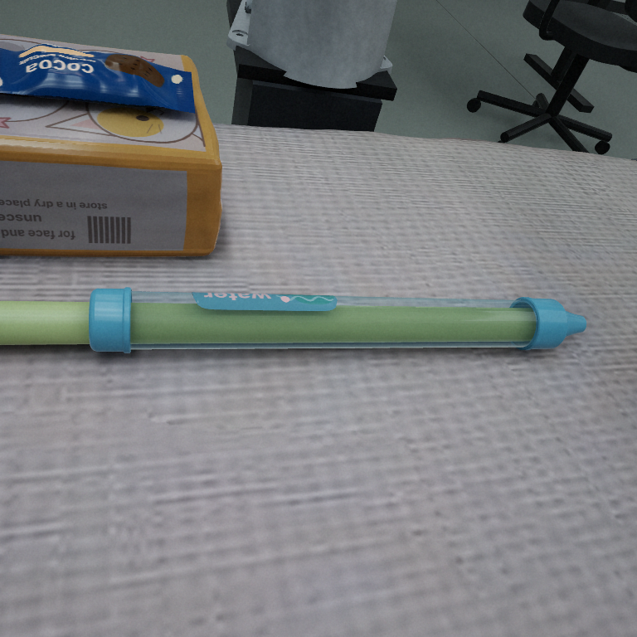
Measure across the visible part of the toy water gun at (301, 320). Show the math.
True size ≈ 30.2 cm
Endpoints: (88, 320), (586, 320)
Size in the image = 586 - 88 = 498 px
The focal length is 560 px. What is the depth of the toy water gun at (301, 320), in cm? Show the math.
Depth = focal length × true size / size in the image = 560 × 30.2 / 498 = 34.0 cm
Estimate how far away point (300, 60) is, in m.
0.560
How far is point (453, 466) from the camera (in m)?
0.295
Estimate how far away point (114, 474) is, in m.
0.251
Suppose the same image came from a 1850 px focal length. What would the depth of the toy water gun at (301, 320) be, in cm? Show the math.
Depth = focal length × true size / size in the image = 1850 × 30.2 / 498 = 112.2 cm
